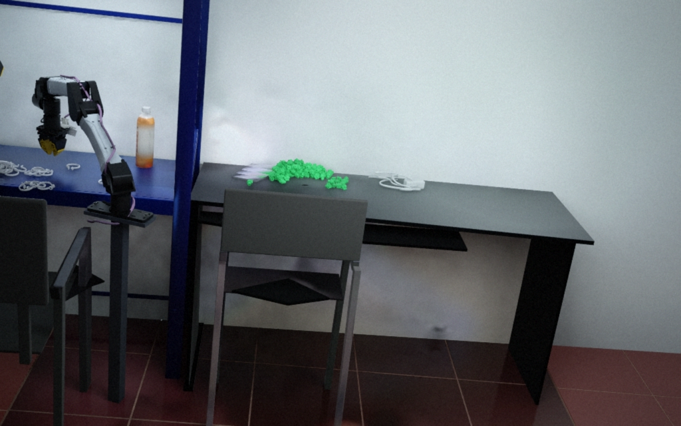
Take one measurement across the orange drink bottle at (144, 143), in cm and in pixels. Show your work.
Actual size ≈ 19.9 cm
Opposite edges: (144, 167), (146, 113)
Apparent size = √((146 − 144)² + (167 − 113)²) = 54 px
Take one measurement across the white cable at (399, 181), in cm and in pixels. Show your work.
Actual size ≈ 20.1 cm
Opposite edges: (373, 176), (424, 187)
Apparent size = √((424 − 373)² + (187 − 176)²) = 52 px
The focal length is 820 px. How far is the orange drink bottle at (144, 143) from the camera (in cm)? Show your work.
Distance = focal length × actual size / apparent size = 820 × 19.9 / 54 = 302.2 cm
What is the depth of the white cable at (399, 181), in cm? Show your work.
Distance = focal length × actual size / apparent size = 820 × 20.1 / 52 = 317.0 cm
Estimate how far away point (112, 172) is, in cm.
252.5
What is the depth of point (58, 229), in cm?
318.5
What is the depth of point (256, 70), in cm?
300.9
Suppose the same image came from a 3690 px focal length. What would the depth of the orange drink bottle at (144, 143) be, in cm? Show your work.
Distance = focal length × actual size / apparent size = 3690 × 19.9 / 54 = 1359.8 cm
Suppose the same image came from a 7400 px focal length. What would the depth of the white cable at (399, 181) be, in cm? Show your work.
Distance = focal length × actual size / apparent size = 7400 × 20.1 / 52 = 2860.4 cm
